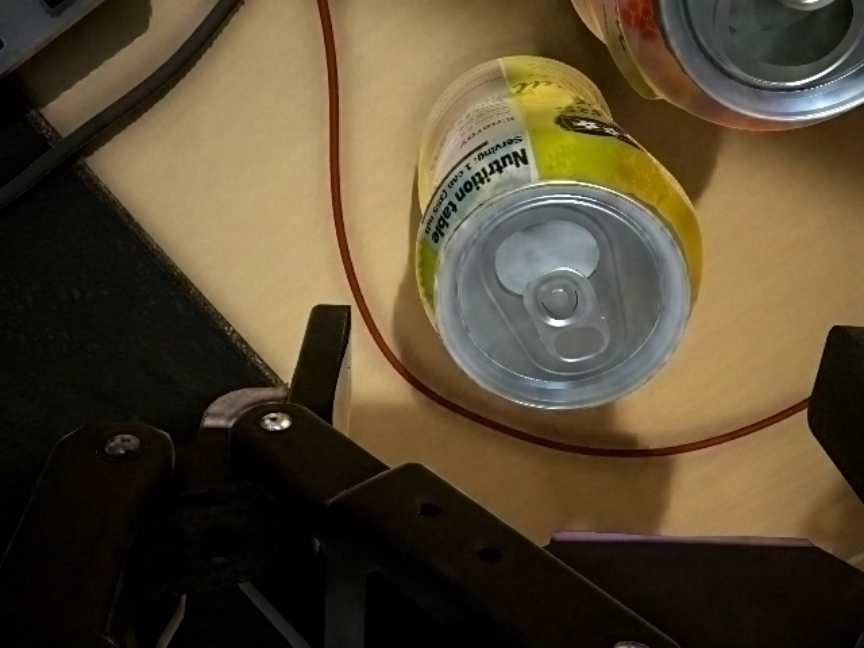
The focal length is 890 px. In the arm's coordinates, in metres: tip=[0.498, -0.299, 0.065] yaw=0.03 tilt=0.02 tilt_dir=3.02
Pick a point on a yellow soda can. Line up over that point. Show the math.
Yellow soda can: at (540, 204)
Spot straight below the gripper: (565, 295)
Gap right in the picture: about -0.007 m
Gap up in the picture: about 0.019 m
Picture right, in the arm's axes = (cos(yaw), sin(yaw)) = (cos(0.03), sin(0.03)) = (1.000, 0.030)
Picture up, in the arm's axes = (-sin(yaw), cos(yaw)) = (-0.030, 1.000)
Move = gap right * picture right + gap up * picture up = -0.007 * (1.000, 0.030) + 0.019 * (-0.030, 1.000) = (-0.008, 0.019) m
New position = tip + move = (0.498, -0.299) + (-0.008, 0.019) = (0.490, -0.280) m
Length of the move = sqrt((-0.008)^2 + 0.019^2) = 0.021 m
Lined up already (within 0.02 m)? 0.021 >= 0.02, so no
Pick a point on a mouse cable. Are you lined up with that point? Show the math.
Mouse cable: at (346, 259)
Spot straight below the gripper: (565, 295)
Gap right in the picture: about -0.056 m
Gap up in the picture: about -0.040 m (as if seen from straight overhead; perspective puts the point's pixel above the landing spot)
Picture right, in the arm's axes = (cos(yaw), sin(yaw)) = (cos(0.03), sin(0.03)) = (1.000, 0.030)
Picture up, in the arm's axes = (-sin(yaw), cos(yaw)) = (-0.030, 1.000)
Move = gap right * picture right + gap up * picture up = -0.056 * (1.000, 0.030) + (-0.040) * (-0.030, 1.000) = (-0.055, -0.042) m
New position = tip + move = (0.498, -0.299) + (-0.055, -0.042) = (0.443, -0.341) m
Length of the move = sqrt((-0.055)^2 + (-0.042)^2) = 0.069 m
Lined up (within 0.02 m)? 0.069 >= 0.02, so no
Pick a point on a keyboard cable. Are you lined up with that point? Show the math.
Keyboard cable: at (158, 80)
Spot straight below the gripper: (565, 295)
Gap right in the picture: about -0.115 m
Gap up in the picture: about 0.018 m
Picture right, in the arm's axes = (cos(yaw), sin(yaw)) = (cos(0.03), sin(0.03)) = (1.000, 0.030)
Picture up, in the arm's axes = (-sin(yaw), cos(yaw)) = (-0.030, 1.000)
Move = gap right * picture right + gap up * picture up = -0.115 * (1.000, 0.030) + 0.018 * (-0.030, 1.000) = (-0.116, 0.015) m
New position = tip + move = (0.498, -0.299) + (-0.116, 0.015) = (0.382, -0.284) m
Length of the move = sqrt((-0.116)^2 + 0.015^2) = 0.117 m
Lined up (within 0.02 m)? 0.117 >= 0.02, so no
